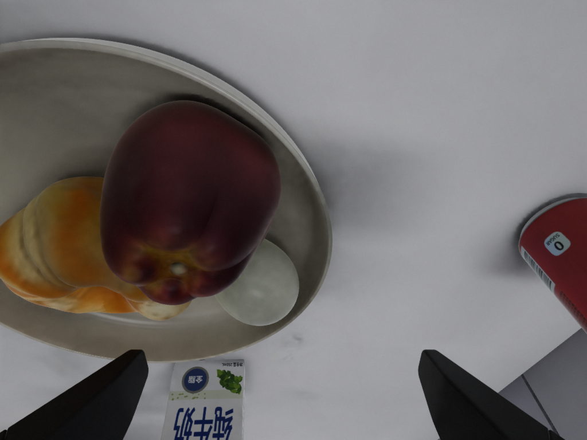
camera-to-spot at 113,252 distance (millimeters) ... 108
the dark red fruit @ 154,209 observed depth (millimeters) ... 100
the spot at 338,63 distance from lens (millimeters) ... 156
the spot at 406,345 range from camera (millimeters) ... 317
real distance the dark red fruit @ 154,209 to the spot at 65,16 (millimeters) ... 101
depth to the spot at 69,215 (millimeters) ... 151
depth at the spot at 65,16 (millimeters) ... 137
